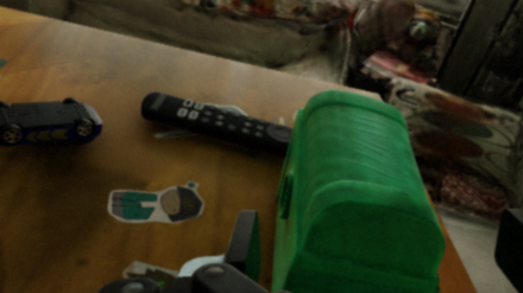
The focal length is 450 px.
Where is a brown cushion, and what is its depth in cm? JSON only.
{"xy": [386, 18], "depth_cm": 171.0}
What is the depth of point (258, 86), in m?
0.475
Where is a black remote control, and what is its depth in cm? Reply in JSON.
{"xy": [181, 113], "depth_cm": 36.3}
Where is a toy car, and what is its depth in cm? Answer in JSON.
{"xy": [84, 119], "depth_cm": 30.5}
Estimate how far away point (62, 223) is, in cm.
26.6
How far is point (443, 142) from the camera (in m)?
1.398
